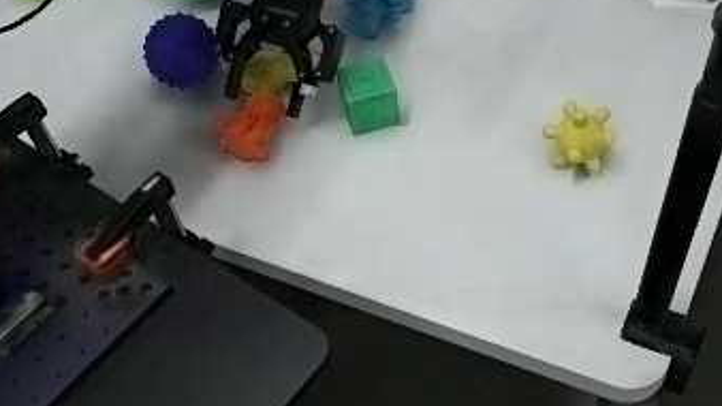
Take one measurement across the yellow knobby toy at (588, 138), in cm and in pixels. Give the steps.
Actual size ≈ 7.2 cm
Edges: (542, 131), (614, 143)
Apparent size = sqrt((614 - 542)^2 + (143 - 131)^2) = 73 px
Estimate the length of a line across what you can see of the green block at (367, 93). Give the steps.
Actual size ≈ 7.5 cm
Edges: (360, 62), (377, 130)
Apparent size = sqrt((377 - 360)^2 + (130 - 62)^2) = 70 px
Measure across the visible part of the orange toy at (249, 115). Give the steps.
Actual size ≈ 7.3 cm
Edges: (233, 155), (258, 94)
Apparent size = sqrt((258 - 233)^2 + (155 - 94)^2) = 66 px
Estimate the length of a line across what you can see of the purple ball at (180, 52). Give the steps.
Actual size ≈ 8.0 cm
Edges: (171, 15), (189, 87)
Apparent size = sqrt((189 - 171)^2 + (87 - 15)^2) = 74 px
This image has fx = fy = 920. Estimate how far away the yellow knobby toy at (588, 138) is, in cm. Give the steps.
Depth = focal length * actual size / apparent size = 920 * 7.2 / 73 = 90.7 cm
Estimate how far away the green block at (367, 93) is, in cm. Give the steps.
Depth = focal length * actual size / apparent size = 920 * 7.5 / 70 = 98.6 cm
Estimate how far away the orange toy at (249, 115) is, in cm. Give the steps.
Depth = focal length * actual size / apparent size = 920 * 7.3 / 66 = 101.8 cm
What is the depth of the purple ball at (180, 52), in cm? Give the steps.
Depth = focal length * actual size / apparent size = 920 * 8.0 / 74 = 99.5 cm
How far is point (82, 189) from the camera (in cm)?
85.9
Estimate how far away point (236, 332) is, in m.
0.754
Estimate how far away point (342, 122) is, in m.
1.024
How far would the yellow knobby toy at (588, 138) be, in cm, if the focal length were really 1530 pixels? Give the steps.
Depth = focal length * actual size / apparent size = 1530 * 7.2 / 73 = 150.9 cm
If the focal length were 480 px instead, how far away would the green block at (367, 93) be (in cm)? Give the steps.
Depth = focal length * actual size / apparent size = 480 * 7.5 / 70 = 51.4 cm
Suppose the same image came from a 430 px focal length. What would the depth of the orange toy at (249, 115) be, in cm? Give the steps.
Depth = focal length * actual size / apparent size = 430 * 7.3 / 66 = 47.6 cm
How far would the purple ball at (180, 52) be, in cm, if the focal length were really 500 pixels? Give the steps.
Depth = focal length * actual size / apparent size = 500 * 8.0 / 74 = 54.1 cm
